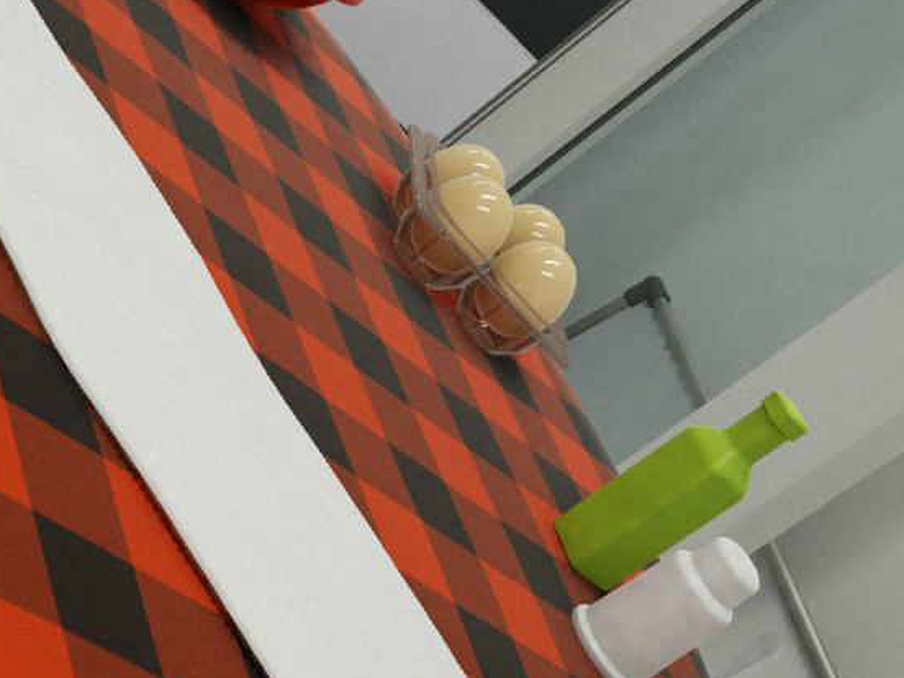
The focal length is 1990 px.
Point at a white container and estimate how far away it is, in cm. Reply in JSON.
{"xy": [629, 646], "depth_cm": 82.3}
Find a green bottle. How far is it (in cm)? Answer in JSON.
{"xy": [719, 469], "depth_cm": 85.6}
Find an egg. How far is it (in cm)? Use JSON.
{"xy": [472, 198], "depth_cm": 95.8}
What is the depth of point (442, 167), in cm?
100.0
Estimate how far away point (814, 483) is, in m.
1.792
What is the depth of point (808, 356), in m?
1.876
